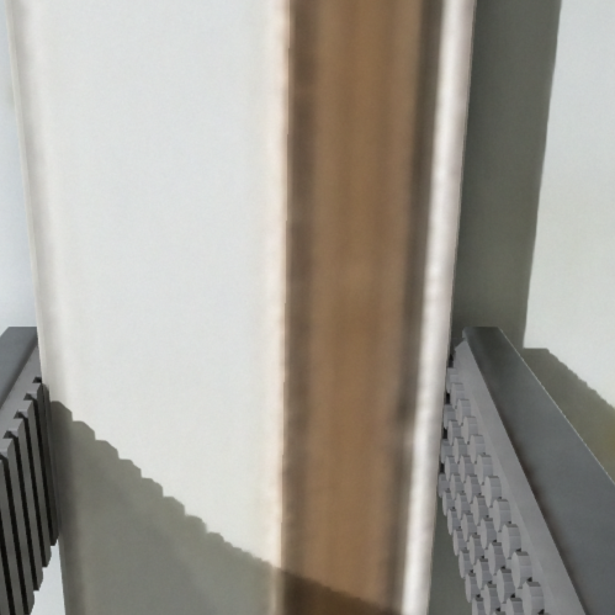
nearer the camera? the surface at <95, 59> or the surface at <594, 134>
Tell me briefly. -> I'd say the surface at <95, 59>.
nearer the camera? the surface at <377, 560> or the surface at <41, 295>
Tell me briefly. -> I'd say the surface at <41, 295>.
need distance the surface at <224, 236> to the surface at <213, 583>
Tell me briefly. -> About 4.7 cm.
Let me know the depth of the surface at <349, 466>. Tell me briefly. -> 11.5 cm.
